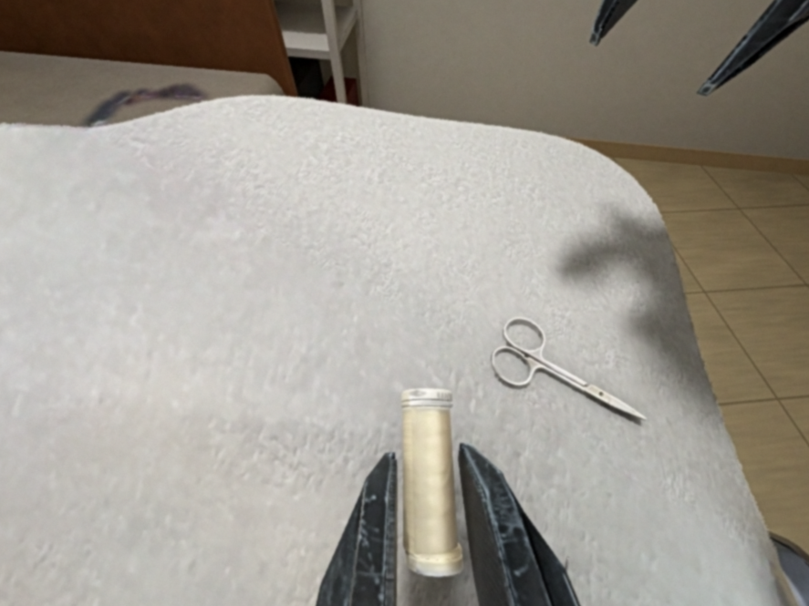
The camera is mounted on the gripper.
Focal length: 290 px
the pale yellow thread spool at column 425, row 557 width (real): 1.6 cm.
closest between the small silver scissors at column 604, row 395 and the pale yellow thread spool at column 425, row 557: The pale yellow thread spool.
